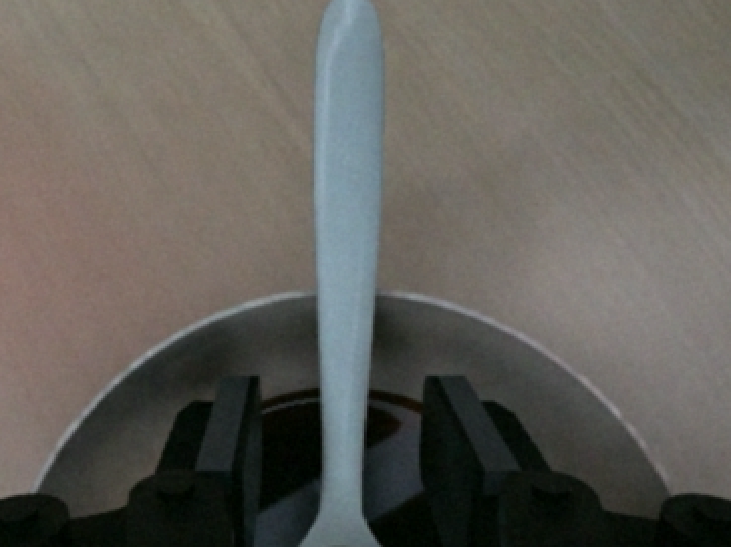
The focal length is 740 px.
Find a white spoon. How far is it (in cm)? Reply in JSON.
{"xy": [351, 264], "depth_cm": 13.0}
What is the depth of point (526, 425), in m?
0.15
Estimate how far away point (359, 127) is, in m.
0.12
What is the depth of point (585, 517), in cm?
9.0
